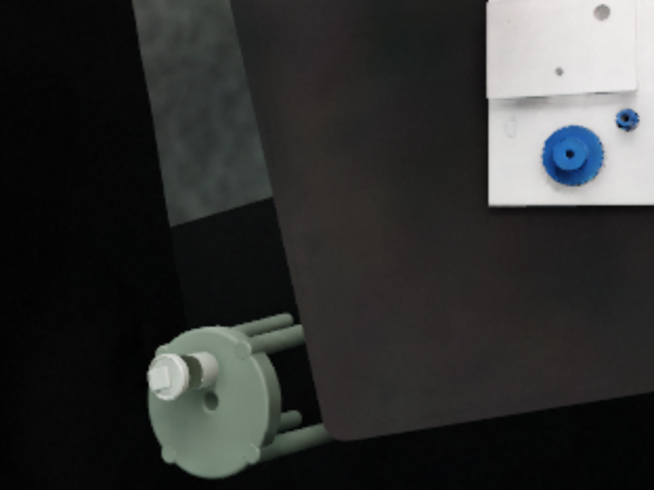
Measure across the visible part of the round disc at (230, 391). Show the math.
True span: about 22.3 cm
Endpoints: (212, 327), (252, 464)
Apparent span = sqrt((252 - 212)^2 + (464 - 327)^2) = 143 px
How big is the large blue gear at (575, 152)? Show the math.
True span: about 6.1 cm
Endpoints: (551, 177), (594, 134)
Apparent span = sqrt((594 - 551)^2 + (177 - 134)^2) = 61 px
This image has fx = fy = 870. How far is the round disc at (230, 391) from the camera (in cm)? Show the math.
Depth = focal length * true span / apparent span = 870 * 22.3 / 143 = 135.7 cm
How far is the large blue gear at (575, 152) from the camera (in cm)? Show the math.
Depth = focal length * true span / apparent span = 870 * 6.1 / 61 = 87.0 cm
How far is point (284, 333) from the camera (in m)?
1.468
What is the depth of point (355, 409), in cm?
98.1
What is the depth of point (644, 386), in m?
0.839
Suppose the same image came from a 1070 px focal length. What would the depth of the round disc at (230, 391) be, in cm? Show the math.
Depth = focal length * true span / apparent span = 1070 * 22.3 / 143 = 166.9 cm
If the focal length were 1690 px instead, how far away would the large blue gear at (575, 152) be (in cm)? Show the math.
Depth = focal length * true span / apparent span = 1690 * 6.1 / 61 = 169.0 cm
